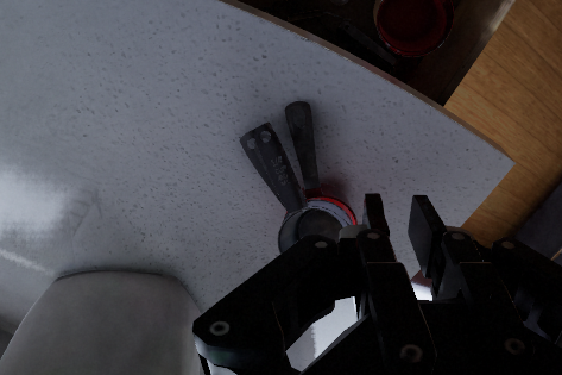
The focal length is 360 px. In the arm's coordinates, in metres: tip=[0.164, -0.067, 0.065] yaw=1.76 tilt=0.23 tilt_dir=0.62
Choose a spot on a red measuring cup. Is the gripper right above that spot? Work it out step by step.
Red measuring cup: pixel (421, 10)
Where the gripper would land: (353, 104)
Gap right in the image ≈ 0.099 m
Gap up in the image ≈ 0.063 m
Image right, in the arm's axes = (cos(yaw), sin(yaw)) = (cos(1.76), sin(1.76)) = (-0.188, 0.982)
Image up, in the arm's axes = (-sin(yaw), cos(yaw)) = (-0.982, -0.188)
Move = gap right × image right + gap up × image up = 0.099 × (-0.188, 0.982) + 0.063 × (-0.982, -0.188) = (-0.080, 0.085) m
New position = tip + move = (0.164, -0.067) + (-0.080, 0.085) = (0.084, 0.018) m
Length of the move = √((-0.080)² + 0.085²) = 0.117 m
Lined up (within 0.02 m)? 0.117 ≥ 0.02, so no
